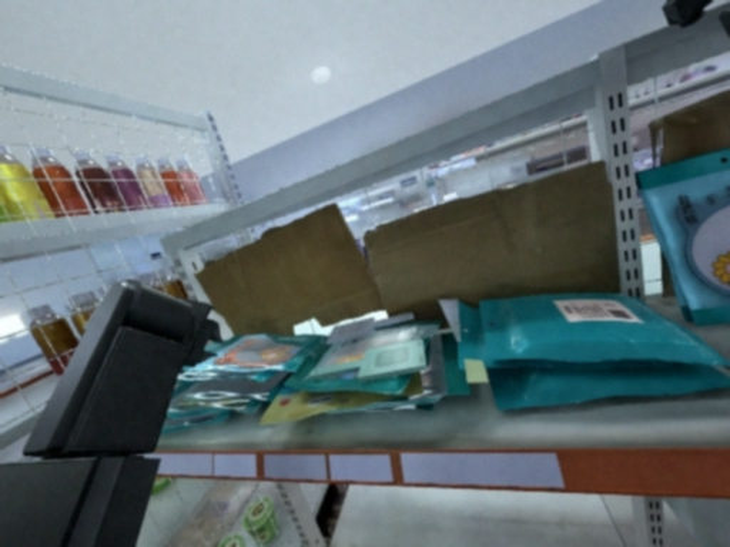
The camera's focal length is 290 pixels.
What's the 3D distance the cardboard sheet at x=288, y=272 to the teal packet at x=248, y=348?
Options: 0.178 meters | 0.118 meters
0.178 meters
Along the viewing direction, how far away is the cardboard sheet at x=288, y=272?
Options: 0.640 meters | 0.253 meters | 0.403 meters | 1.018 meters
0.640 meters
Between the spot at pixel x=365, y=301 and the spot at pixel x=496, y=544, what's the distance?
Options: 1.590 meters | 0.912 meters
0.912 meters
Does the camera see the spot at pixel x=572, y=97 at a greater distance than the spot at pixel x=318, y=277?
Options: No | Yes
No
